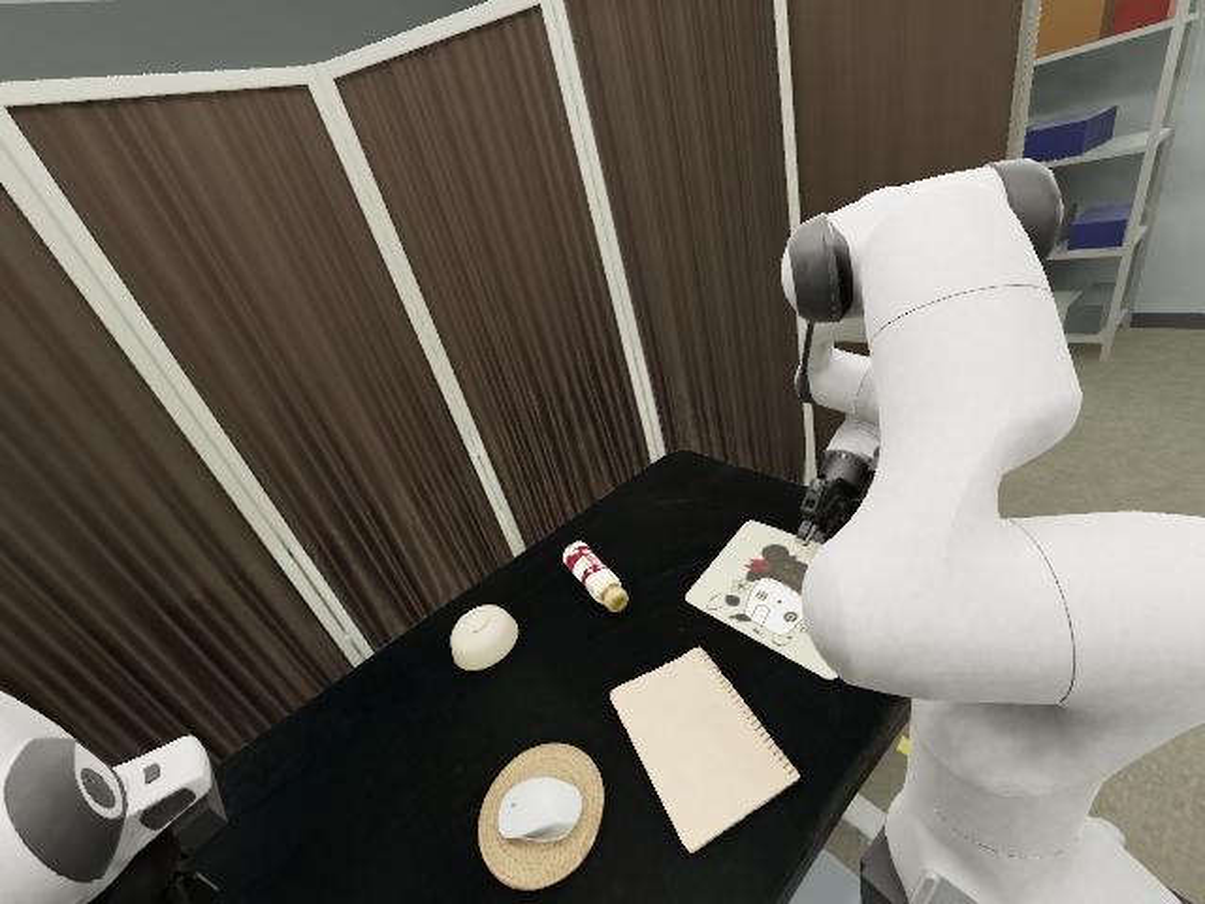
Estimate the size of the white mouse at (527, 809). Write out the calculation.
Physical size ≈ 10.1 cm
Edge pixels: (499, 809), (581, 809)
Size in pixels = 581 − 499 = 82 px
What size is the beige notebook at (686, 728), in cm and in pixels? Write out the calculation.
Physical size ≈ 21.0 cm
Edge pixels: (648, 672), (745, 815)
Size in pixels = √((745 − 648)² + (815 − 672)²) = 173 px
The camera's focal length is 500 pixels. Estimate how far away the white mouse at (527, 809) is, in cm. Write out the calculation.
Distance from the camera = focal length × physical size ÷ size in pixels = 500 × 10.1 ÷ 82 = 61.6 cm
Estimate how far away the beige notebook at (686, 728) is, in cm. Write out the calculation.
Distance from the camera = focal length × physical size ÷ size in pixels = 500 × 21.0 ÷ 173 = 60.7 cm
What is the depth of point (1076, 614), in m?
0.262
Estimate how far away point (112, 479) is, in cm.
97.1
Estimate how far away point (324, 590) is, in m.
1.283
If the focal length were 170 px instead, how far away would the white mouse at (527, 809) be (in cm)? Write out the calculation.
Distance from the camera = focal length × physical size ÷ size in pixels = 170 × 10.1 ÷ 82 = 20.9 cm
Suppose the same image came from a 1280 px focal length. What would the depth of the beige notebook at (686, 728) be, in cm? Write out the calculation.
Distance from the camera = focal length × physical size ÷ size in pixels = 1280 × 21.0 ÷ 173 = 155.4 cm
